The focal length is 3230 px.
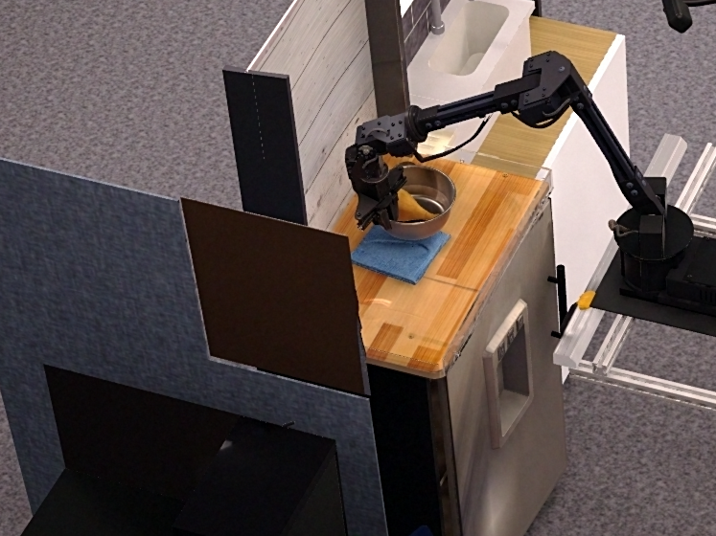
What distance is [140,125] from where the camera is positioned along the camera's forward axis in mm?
5595

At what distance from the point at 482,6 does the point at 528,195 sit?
44.0 cm

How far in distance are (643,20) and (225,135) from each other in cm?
77.1

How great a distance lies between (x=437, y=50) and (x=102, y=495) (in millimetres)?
861

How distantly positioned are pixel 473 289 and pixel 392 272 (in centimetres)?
11.5

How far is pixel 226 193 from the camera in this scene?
544.7cm

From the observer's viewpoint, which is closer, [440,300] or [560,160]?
[440,300]

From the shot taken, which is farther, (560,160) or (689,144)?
(689,144)

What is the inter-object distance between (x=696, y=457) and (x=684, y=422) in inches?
3.02

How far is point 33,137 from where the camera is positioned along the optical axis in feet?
18.36

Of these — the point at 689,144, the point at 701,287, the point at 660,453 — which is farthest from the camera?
the point at 689,144

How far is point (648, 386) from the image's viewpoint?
166.29 inches

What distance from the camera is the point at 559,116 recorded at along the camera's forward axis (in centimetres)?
413.3

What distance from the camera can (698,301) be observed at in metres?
4.26

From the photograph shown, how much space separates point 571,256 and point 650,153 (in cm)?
57.8

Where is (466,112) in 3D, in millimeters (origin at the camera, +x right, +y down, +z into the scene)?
(140, -201, 4166)

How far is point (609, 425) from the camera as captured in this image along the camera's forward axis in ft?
16.34

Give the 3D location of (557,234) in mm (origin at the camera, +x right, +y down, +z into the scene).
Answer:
(297, -51, 4809)

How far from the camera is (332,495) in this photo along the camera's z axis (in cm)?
418.3

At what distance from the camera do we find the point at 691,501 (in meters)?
4.85

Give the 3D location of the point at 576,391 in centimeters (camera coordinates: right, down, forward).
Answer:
(34.1, 19.4, 503.9)

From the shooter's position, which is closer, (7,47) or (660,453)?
(660,453)

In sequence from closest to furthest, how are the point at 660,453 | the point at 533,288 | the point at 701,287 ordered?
the point at 701,287 → the point at 533,288 → the point at 660,453
